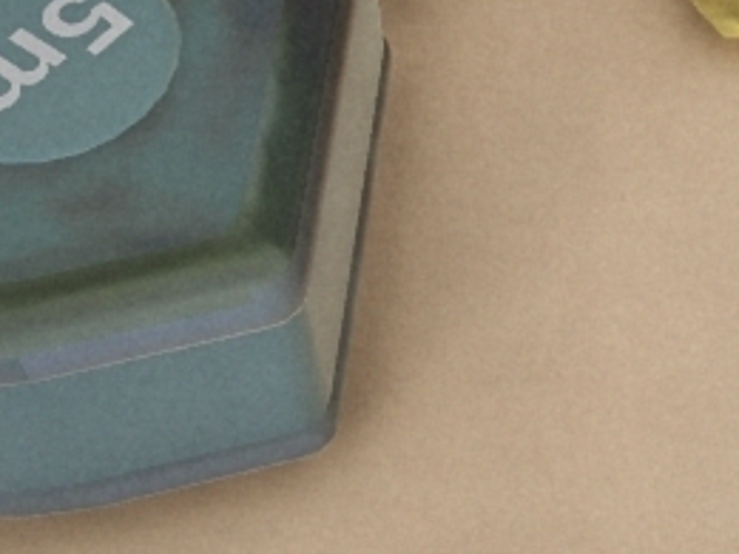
* **pixel (208,115) distance from viewpoint:** 0.196 m.
* **pixel (282,478) depth from viewpoint:** 0.216 m.
* **pixel (265,436) z-depth:** 0.208 m.
* **pixel (365,191) z-depth:** 0.229 m.
* **pixel (416,61) camera range:** 0.253 m.
* **depth of pixel (672,492):** 0.209 m.
* **lens-to-pixel (618,254) distance:** 0.230 m.
* **estimated 3D distance, pixel (282,478) to pixel (208,115):** 0.052 m.
